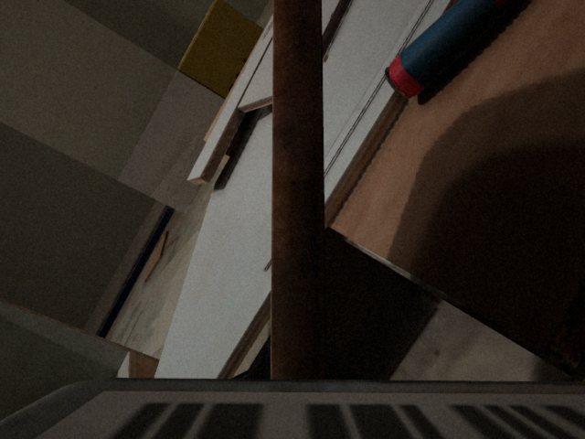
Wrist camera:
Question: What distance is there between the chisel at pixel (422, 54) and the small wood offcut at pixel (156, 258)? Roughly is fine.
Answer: ~185cm

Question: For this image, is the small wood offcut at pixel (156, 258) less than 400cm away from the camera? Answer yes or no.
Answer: yes

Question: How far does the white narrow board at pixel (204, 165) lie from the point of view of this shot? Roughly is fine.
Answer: ~79cm

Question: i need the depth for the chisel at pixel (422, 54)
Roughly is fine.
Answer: ~34cm

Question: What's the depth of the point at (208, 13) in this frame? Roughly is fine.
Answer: ~189cm

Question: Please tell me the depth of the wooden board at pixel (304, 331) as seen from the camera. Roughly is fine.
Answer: ~12cm

